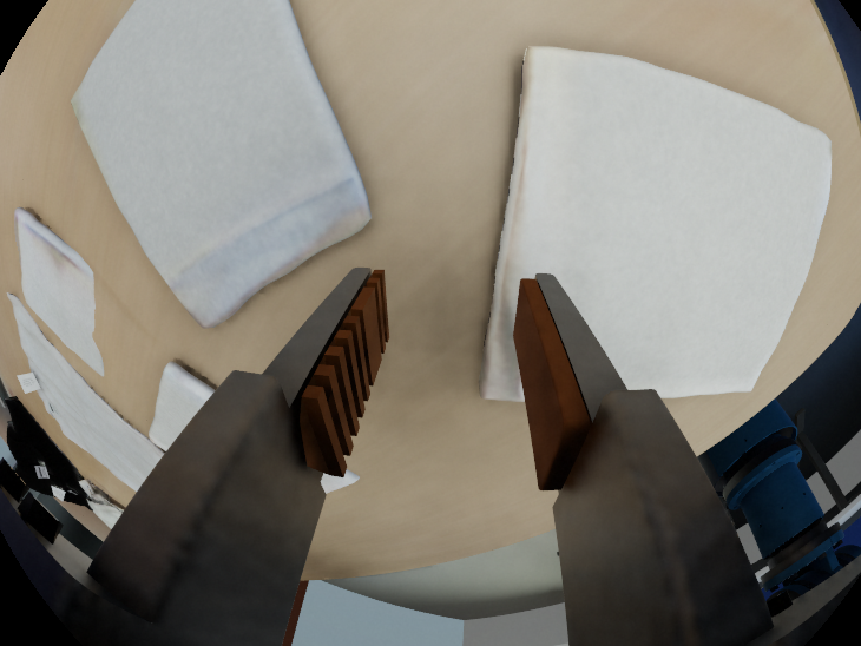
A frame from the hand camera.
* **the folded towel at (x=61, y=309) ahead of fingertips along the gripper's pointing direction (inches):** 2.2
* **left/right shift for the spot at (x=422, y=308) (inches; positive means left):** +0.5
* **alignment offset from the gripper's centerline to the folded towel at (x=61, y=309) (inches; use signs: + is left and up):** [+12.9, -1.8]
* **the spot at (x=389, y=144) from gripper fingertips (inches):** 2.8
